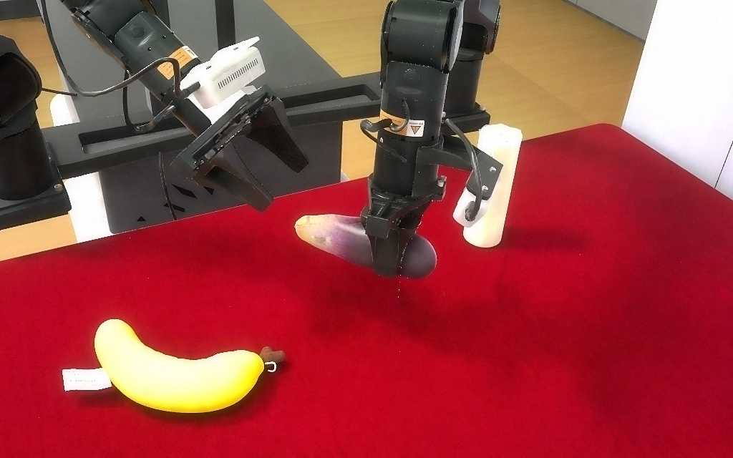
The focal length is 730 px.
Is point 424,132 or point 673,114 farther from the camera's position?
point 673,114

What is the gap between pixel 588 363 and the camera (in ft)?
2.55

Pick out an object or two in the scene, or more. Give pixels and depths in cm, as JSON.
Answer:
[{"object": "yellow plush banana", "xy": [127, 364], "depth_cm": 68.2}]

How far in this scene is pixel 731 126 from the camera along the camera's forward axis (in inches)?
41.46

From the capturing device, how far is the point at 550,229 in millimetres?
970

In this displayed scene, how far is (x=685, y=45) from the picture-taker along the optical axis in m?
1.09

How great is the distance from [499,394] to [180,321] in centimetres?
34.7

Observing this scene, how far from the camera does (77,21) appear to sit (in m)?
0.68

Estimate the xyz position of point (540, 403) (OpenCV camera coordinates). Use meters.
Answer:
(0.173, 0.174, 0.729)

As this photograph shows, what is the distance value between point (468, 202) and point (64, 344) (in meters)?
0.45

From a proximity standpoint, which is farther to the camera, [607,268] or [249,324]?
[607,268]

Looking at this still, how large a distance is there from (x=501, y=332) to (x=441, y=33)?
0.35m

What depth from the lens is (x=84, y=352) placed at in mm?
752

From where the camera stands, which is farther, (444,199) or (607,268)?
(444,199)

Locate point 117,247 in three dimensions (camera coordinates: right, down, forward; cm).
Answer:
(-30.3, 2.3, 89.1)

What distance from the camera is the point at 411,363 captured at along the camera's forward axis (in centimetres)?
76.4

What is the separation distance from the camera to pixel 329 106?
3.830 feet

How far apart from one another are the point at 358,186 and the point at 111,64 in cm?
52.2
